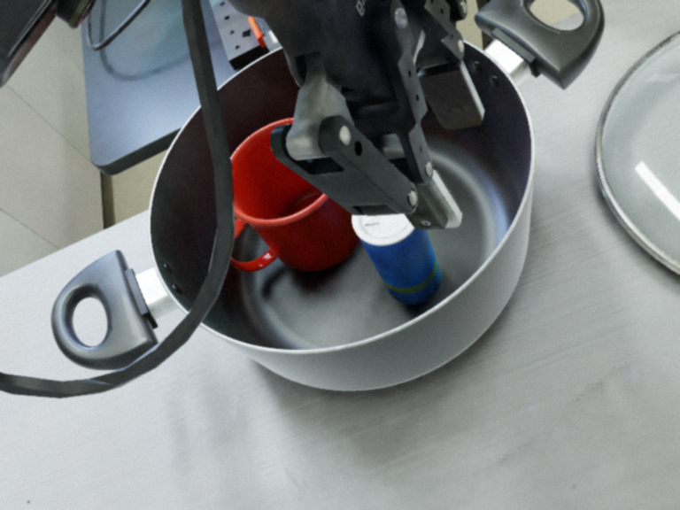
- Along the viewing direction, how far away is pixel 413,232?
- Around 31 cm.
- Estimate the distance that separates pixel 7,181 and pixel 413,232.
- My estimate is 137 cm.
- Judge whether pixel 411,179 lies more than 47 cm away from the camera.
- No
